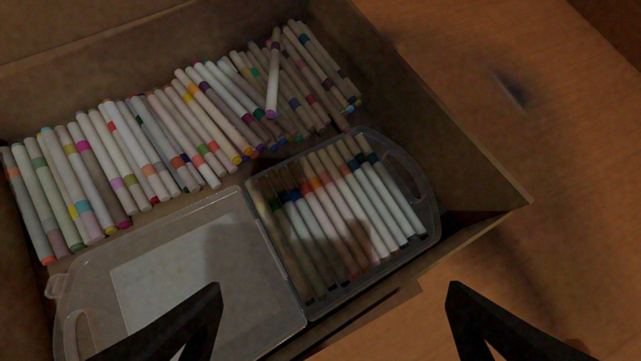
Identify the one nearer the gripper fingertips: the white marker at (315,205) or pixel (4,232).
(A) the white marker at (315,205)
(B) pixel (4,232)
Answer: (A) the white marker at (315,205)
Pixel (185,142) closer than 96 mm to the fingertips?
(A) No
(B) Yes
Answer: (A) No
Work out how much the end effector should move sideways and vertically to point at pixel (358,134).
(A) 32 mm right, then 14 mm up
(B) 32 mm left, then 14 mm up
Answer: (A) 32 mm right, then 14 mm up
